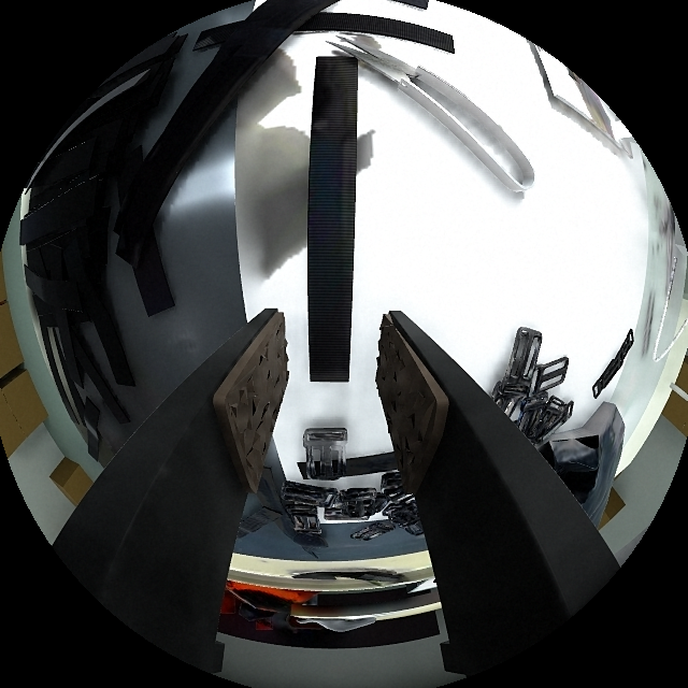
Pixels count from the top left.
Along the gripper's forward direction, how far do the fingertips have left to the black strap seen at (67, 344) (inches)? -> 0.5 inches
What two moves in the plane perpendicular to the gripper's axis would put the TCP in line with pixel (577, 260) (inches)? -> 5.3 inches right and 1.6 inches up
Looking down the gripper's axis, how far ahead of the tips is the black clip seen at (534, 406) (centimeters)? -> 1.6 centimeters
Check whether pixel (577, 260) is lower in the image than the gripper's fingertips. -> no
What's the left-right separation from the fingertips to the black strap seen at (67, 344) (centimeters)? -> 17.4 centimeters left
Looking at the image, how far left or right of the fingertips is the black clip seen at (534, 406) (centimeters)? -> 12.1 centimeters right
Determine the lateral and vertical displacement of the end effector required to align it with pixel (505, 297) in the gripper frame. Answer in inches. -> 3.1 inches right and 0.6 inches up
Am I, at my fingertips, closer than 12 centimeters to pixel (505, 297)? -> yes
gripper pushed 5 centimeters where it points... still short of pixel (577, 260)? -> no
